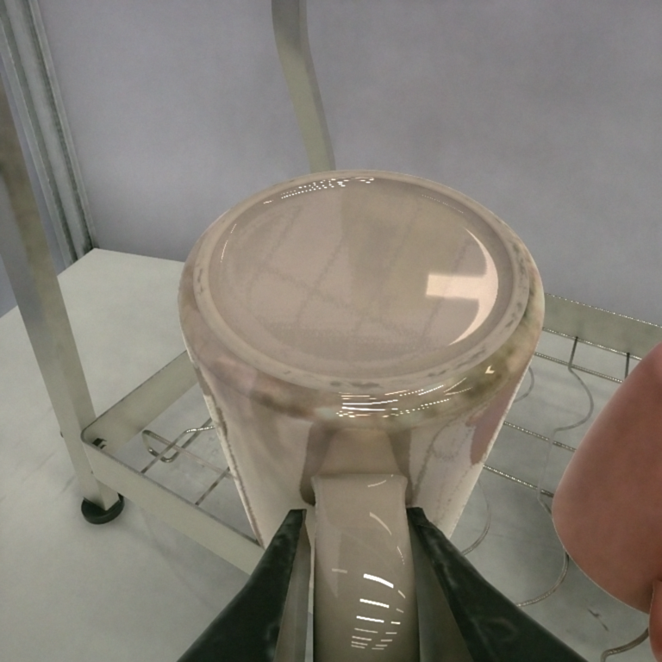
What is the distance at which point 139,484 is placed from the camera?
9.33 inches

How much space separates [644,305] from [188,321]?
0.55 meters

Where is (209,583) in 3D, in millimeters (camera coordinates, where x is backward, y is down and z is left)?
(-271, 137, 66)

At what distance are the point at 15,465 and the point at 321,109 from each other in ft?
1.05

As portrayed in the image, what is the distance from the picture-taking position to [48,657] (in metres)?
0.24

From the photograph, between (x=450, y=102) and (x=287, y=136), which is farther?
(x=287, y=136)

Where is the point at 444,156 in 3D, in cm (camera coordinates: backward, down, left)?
(-48.2, -16.9, -11.0)

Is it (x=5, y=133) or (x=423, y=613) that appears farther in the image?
(x=5, y=133)

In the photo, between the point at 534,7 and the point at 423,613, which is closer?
the point at 423,613

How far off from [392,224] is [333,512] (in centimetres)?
7.2

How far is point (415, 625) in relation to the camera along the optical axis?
8.5 centimetres

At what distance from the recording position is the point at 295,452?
0.330 ft

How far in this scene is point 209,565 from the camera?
0.28m

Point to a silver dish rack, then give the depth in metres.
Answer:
[61, 359], 0.226 metres

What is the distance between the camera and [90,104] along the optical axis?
0.53m

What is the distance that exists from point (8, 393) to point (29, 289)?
0.22 metres

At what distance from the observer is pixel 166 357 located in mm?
422

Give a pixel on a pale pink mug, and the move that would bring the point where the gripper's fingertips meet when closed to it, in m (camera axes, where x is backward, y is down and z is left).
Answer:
[372,336], offset (0.013, -0.038, -0.002)

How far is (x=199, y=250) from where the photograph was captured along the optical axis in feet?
0.39
